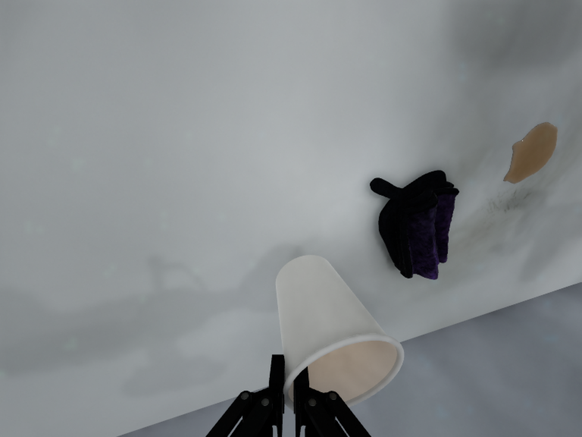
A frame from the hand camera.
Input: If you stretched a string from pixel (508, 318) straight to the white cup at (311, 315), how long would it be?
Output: 0.549 m.
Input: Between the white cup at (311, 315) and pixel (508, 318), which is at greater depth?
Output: Pixel (508, 318).
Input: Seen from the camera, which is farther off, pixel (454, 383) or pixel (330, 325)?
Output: Pixel (454, 383).
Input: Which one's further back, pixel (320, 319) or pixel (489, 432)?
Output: Pixel (489, 432).
